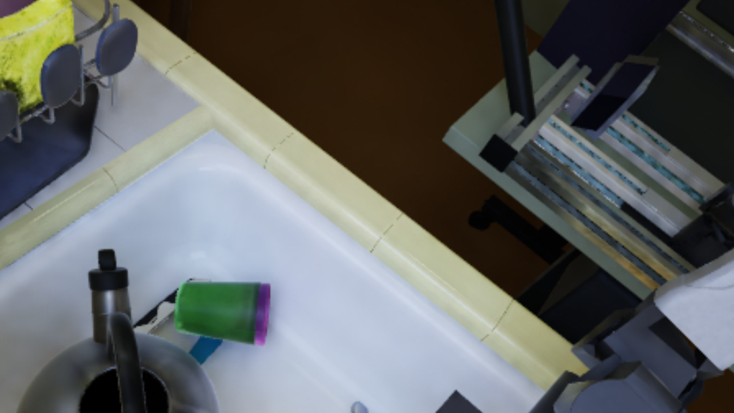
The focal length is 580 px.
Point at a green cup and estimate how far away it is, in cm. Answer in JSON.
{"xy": [262, 318], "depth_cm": 63.6}
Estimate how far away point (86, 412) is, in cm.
59.7
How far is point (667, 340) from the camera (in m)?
0.422
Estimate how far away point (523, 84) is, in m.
0.725
